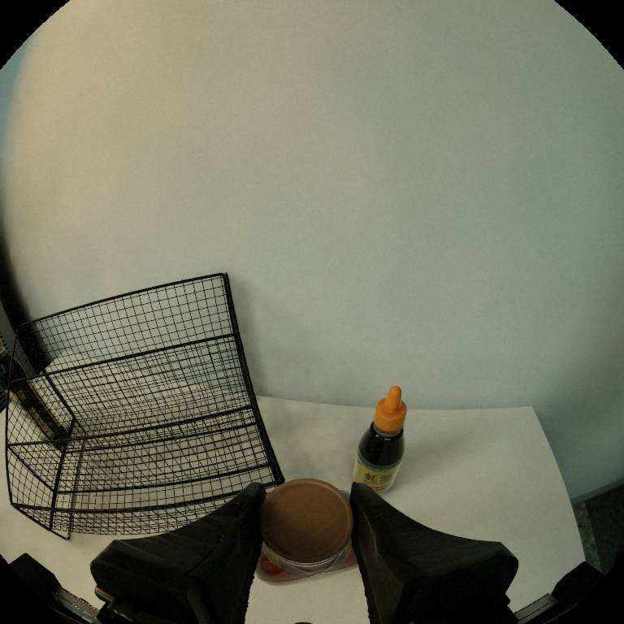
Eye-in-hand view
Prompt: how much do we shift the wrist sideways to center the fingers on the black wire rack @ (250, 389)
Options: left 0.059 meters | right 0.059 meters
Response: left 0.059 meters

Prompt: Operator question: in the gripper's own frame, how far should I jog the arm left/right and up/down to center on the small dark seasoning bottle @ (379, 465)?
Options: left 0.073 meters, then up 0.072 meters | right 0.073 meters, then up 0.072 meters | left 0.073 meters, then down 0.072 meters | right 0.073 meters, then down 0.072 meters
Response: right 0.073 meters, then down 0.072 meters

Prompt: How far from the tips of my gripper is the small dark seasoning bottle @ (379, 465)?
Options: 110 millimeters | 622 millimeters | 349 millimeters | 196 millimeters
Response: 196 millimeters

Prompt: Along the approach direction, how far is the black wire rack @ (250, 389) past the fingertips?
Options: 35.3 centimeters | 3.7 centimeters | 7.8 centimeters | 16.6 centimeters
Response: 16.6 centimeters

